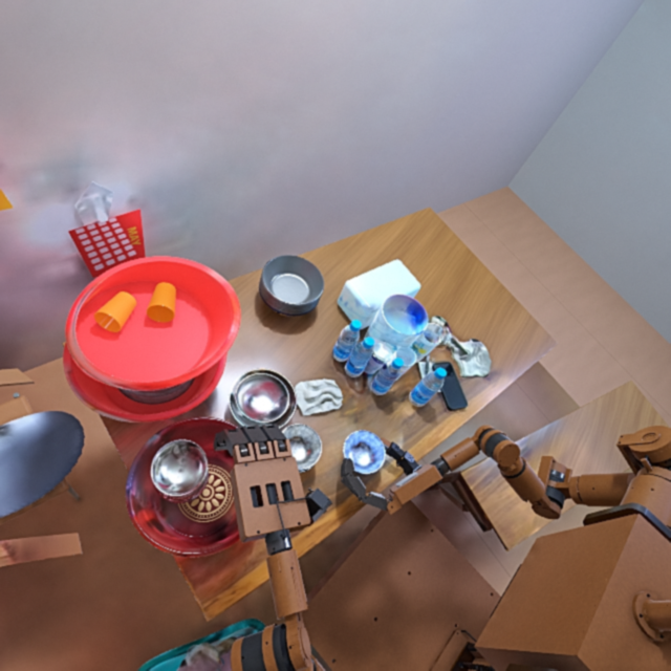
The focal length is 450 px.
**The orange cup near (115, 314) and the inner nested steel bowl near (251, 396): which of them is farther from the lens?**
Of the pair the orange cup near (115, 314) and the inner nested steel bowl near (251, 396), the one farther out is the inner nested steel bowl.

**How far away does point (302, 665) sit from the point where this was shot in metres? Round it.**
From the viewpoint of this photo, point (302, 665) is 0.7 m away.

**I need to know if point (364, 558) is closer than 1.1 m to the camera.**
no

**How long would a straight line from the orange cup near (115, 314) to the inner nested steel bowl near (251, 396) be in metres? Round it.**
The direct distance between the orange cup near (115, 314) and the inner nested steel bowl near (251, 396) works out to 0.4 m.

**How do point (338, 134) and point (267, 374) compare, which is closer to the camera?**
Between point (338, 134) and point (267, 374), the one more in the foreground is point (267, 374).

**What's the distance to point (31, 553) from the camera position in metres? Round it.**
The camera is separated from point (31, 553) by 1.0 m.

